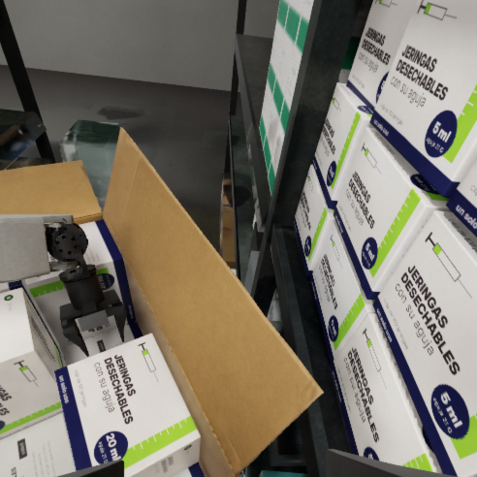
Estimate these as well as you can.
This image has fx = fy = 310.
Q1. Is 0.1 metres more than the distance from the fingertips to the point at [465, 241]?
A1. no

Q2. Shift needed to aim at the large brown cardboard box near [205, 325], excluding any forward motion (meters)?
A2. left by 0.042 metres, up by 0.009 metres

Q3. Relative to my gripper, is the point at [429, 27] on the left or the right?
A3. right

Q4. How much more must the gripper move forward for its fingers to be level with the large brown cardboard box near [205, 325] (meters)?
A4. ~0.334 metres

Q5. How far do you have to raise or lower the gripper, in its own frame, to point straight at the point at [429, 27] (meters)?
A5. up by 0.322 metres

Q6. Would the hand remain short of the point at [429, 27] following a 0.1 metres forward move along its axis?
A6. yes

